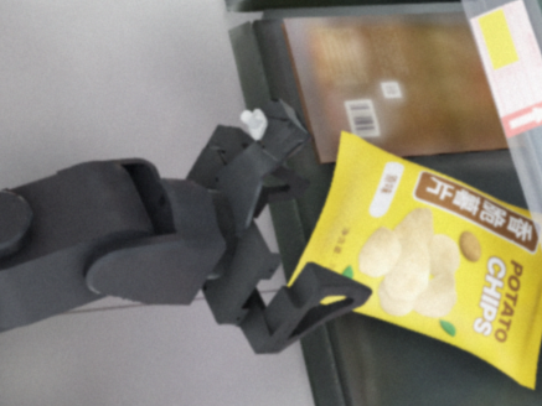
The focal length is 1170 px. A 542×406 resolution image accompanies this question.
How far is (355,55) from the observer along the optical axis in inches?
44.57

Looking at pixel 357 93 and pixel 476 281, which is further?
pixel 357 93

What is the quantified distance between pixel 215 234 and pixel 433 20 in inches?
22.27

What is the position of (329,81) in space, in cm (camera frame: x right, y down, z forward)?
(5.6, -11.7, 111.4)

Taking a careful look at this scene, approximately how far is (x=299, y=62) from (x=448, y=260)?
254mm

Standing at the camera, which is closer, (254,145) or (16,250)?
(16,250)

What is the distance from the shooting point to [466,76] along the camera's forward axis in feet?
3.790

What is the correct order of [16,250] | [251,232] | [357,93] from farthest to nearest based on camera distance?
1. [357,93]
2. [251,232]
3. [16,250]

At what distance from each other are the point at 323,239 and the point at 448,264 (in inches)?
4.35

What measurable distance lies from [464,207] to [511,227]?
1.80 inches

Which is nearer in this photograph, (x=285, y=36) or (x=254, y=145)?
(x=254, y=145)

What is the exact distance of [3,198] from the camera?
662 millimetres

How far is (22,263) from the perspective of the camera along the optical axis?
2.122 ft

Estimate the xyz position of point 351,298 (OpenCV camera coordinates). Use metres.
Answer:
(0.053, 0.063, 0.765)

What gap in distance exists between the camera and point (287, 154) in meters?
0.696

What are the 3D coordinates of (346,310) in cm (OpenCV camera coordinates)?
(5.0, 7.0, 76.6)

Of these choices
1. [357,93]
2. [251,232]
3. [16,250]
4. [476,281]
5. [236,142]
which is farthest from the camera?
[357,93]

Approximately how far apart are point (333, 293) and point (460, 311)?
293 mm

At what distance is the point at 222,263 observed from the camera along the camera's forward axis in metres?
0.722

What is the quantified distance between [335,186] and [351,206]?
2.8cm

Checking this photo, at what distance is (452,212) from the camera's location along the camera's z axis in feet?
3.349

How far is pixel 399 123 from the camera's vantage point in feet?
3.634

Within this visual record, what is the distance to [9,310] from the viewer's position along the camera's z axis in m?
0.674
